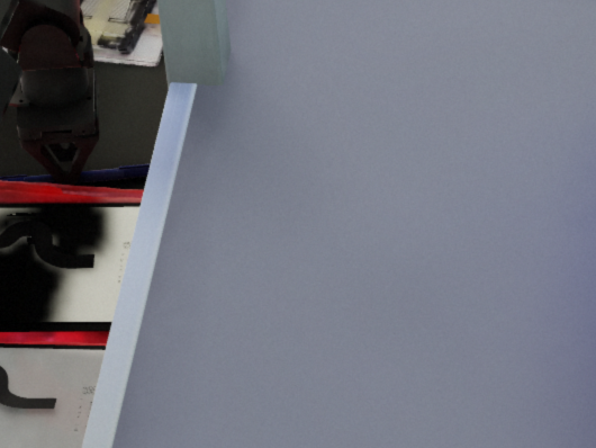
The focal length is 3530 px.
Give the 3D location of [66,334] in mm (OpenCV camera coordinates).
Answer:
(-186, 89, 2855)

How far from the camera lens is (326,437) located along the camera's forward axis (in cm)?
222.6

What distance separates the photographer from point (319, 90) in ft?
8.072

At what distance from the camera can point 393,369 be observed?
226.4cm

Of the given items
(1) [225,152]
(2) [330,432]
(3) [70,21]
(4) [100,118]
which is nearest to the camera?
(2) [330,432]

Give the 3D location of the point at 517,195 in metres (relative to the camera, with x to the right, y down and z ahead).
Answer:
(0.148, -0.019, 2.372)

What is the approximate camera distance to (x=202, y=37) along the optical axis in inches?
96.13

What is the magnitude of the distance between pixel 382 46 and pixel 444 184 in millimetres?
149

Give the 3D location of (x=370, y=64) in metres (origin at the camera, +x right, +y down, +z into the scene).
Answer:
(0.051, -0.112, 2.476)

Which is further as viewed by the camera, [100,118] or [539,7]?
[100,118]

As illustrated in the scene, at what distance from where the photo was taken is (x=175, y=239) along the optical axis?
236.4 cm

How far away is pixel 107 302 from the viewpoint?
287.1 centimetres

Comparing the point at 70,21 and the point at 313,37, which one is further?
the point at 70,21

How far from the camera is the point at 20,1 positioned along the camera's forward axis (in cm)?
289.7

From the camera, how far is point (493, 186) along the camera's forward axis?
7.807 feet

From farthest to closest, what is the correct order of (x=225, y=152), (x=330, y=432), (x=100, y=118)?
1. (x=100, y=118)
2. (x=225, y=152)
3. (x=330, y=432)

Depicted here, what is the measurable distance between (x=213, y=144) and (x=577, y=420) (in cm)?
35.9

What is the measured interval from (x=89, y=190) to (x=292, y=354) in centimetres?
73.2

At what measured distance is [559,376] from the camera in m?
2.250

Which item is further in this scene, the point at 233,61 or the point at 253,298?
the point at 233,61

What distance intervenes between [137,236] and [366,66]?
223mm

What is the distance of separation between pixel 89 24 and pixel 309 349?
0.983m

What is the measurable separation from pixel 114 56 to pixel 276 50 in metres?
0.712
